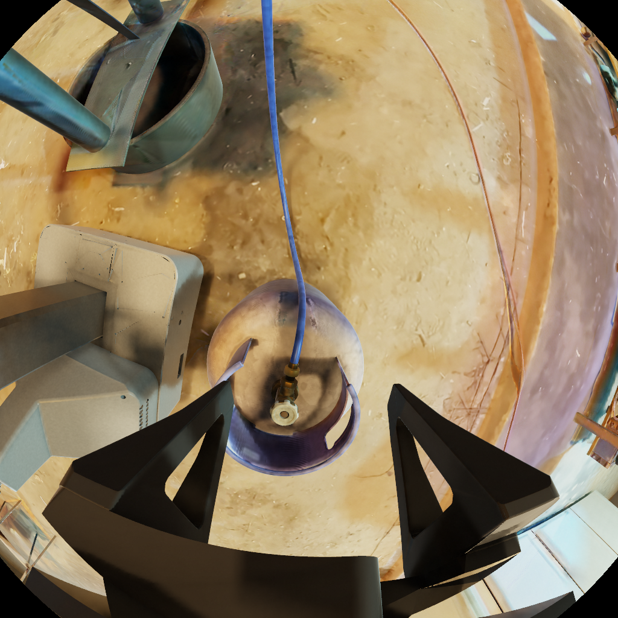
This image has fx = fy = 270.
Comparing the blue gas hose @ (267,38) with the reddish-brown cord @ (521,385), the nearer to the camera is the blue gas hose.
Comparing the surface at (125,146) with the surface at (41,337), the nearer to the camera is the surface at (41,337).
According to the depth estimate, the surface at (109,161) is 19.0 inches from the camera.
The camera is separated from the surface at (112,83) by 16.6 inches.
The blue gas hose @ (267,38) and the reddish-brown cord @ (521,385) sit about 49.2 inches from each other.
